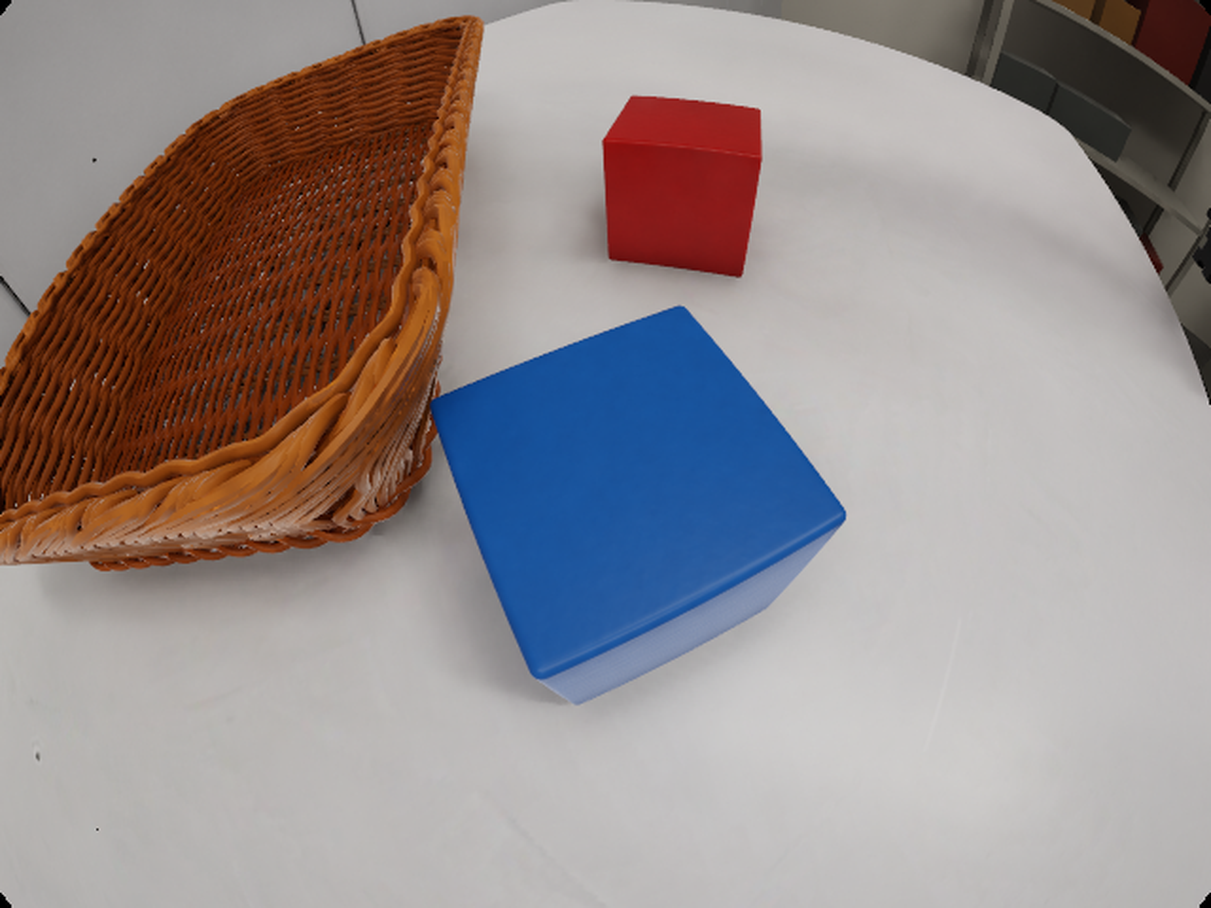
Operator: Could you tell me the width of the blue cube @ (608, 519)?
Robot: About 0.048 m
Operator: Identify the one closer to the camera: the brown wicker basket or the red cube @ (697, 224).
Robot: The brown wicker basket
